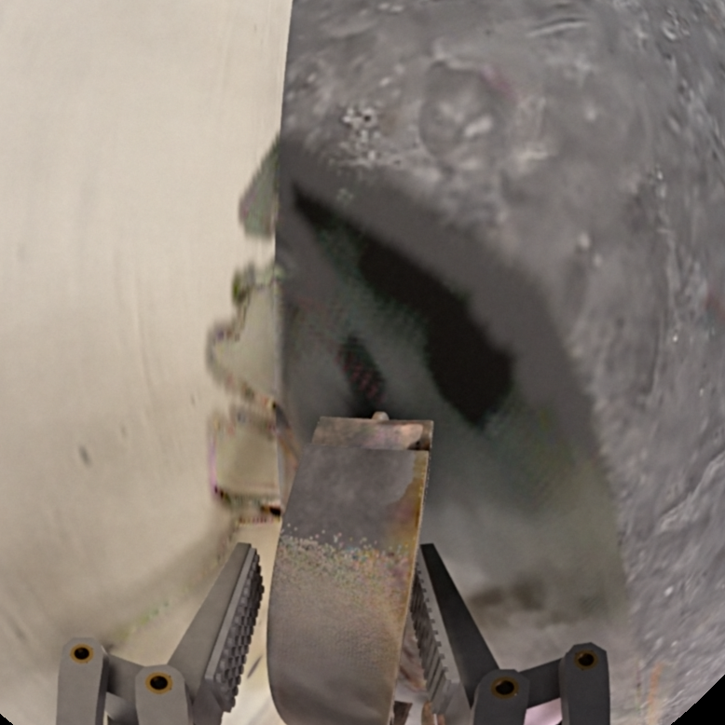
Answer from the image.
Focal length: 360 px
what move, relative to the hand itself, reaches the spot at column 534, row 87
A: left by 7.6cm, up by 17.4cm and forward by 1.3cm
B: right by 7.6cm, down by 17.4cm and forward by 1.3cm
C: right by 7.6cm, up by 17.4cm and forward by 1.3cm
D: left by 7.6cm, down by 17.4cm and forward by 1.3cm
C
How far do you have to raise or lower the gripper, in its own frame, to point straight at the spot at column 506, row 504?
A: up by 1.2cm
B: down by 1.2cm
A
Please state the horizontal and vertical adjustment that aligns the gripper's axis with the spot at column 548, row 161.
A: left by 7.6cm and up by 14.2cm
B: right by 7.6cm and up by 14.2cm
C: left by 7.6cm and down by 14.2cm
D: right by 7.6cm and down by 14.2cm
B
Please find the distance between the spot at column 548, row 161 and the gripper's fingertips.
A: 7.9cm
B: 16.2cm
B
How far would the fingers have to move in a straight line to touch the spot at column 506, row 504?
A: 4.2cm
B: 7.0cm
B
